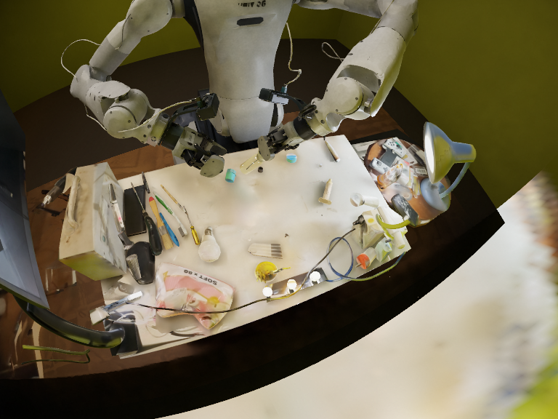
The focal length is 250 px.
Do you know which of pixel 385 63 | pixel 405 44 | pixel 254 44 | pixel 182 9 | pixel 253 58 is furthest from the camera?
pixel 253 58

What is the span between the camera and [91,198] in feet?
1.542

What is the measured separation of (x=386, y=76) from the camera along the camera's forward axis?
404 millimetres

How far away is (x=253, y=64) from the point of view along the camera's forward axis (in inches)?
25.89

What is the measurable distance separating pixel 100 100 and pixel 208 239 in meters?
0.414

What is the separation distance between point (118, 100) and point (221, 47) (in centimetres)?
32.3

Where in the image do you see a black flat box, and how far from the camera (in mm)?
(135,220), 622 mm

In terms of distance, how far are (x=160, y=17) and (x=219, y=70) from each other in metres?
0.245

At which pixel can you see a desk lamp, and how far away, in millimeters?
(452,152), 596 millimeters

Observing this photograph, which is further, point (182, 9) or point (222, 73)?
point (222, 73)

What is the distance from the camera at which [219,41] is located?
553 millimetres

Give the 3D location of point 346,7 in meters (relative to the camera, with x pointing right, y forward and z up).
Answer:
(0.184, 0.527, 0.553)

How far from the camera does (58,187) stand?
0.448m

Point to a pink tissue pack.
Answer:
[192, 291]

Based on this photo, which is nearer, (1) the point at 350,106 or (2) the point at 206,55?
(1) the point at 350,106

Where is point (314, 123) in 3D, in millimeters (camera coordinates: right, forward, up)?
(70, 480, 170)

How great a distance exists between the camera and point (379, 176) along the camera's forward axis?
31.26 inches

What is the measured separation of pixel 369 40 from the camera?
424mm

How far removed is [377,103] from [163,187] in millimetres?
600

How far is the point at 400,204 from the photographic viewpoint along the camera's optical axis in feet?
2.478
